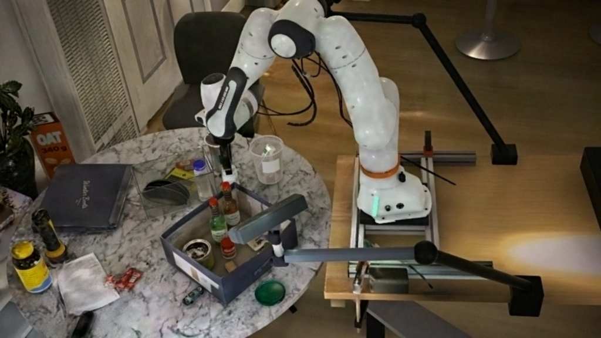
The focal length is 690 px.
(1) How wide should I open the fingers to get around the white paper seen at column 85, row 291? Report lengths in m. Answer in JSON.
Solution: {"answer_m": 0.14}
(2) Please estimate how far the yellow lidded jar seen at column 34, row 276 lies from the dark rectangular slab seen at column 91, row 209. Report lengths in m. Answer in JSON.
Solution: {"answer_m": 0.35}
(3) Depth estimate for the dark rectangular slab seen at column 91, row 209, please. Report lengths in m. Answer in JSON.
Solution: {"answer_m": 2.31}
